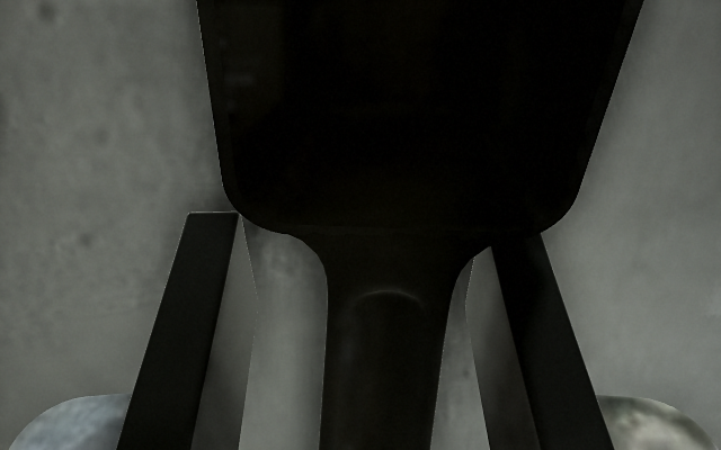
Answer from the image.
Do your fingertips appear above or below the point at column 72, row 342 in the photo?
The fingertips appear above the point at column 72, row 342 in the photo.
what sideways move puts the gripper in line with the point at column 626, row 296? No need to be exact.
Something like 0.05 meters right.
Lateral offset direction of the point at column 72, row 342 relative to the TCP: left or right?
Left, no doubt.
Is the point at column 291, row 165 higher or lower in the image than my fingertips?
In the image, the point at column 291, row 165 appears higher than the fingertips.
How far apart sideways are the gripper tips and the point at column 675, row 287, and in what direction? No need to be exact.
Looks like 0.06 meters right.
